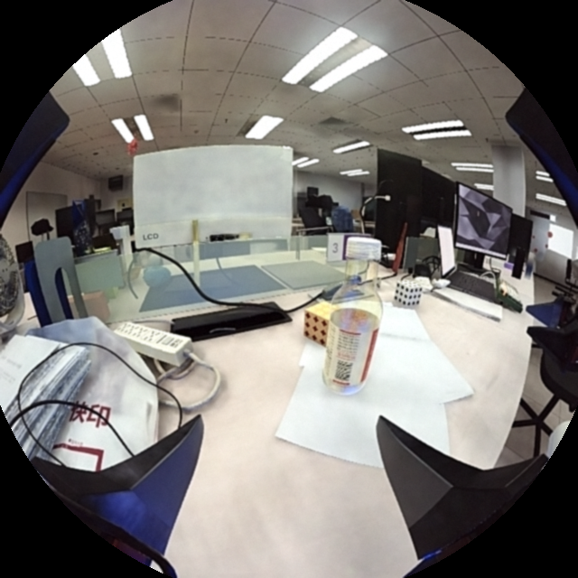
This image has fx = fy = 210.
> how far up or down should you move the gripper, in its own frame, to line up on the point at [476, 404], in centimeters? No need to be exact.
down: 12 cm
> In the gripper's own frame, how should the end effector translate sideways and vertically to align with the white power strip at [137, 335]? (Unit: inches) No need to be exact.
left: 10 in, down: 2 in
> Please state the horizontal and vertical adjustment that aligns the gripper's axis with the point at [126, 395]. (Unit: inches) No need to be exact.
left: 8 in, down: 3 in
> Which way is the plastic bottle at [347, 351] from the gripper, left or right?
right
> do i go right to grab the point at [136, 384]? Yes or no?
no
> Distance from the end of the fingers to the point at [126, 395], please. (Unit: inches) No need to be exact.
about 9 in
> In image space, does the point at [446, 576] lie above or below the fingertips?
below
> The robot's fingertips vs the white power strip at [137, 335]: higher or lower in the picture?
lower
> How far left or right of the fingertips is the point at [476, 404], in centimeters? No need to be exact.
right: 28 cm
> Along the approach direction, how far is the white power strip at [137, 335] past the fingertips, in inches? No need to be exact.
about 8 in
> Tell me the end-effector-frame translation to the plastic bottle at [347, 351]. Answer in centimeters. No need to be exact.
right: 6 cm, down: 3 cm, forward: 14 cm
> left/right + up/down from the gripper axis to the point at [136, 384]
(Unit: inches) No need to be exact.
left: 8 in, down: 3 in
